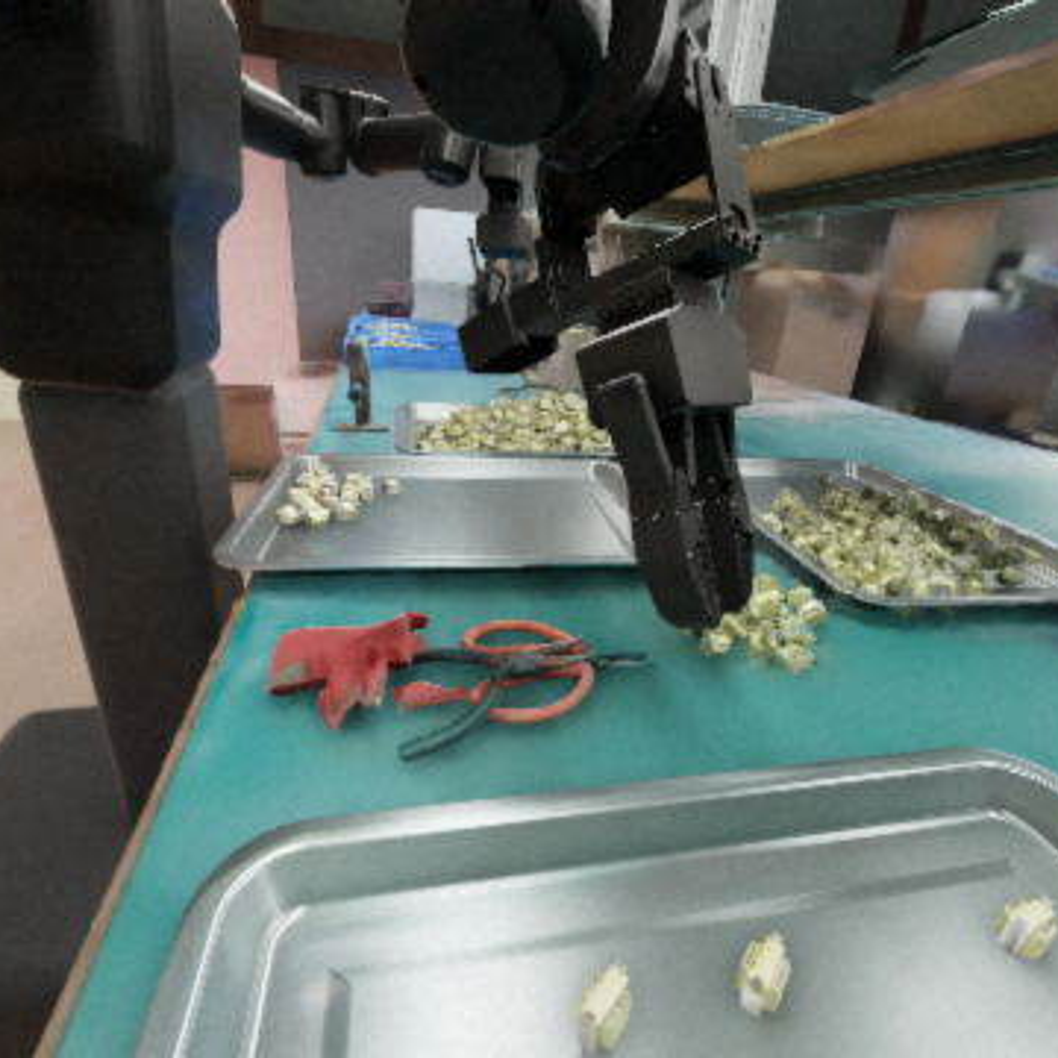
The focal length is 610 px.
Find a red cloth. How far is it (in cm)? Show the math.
Pixel: (348, 650)
Endpoints: (265, 688), (408, 665)
Size in pixels = sqrt((408 - 265)^2 + (688 - 665)^2) = 145 px
Physical size: about 7.4 cm
Depth = focal length * physical size / size in pixels = 610 * 7.4 / 145 = 31.1 cm
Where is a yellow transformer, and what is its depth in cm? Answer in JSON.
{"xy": [606, 991], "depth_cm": 18.5}
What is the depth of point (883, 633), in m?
0.432
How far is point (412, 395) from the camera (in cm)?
113.3
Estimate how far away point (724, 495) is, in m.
0.327
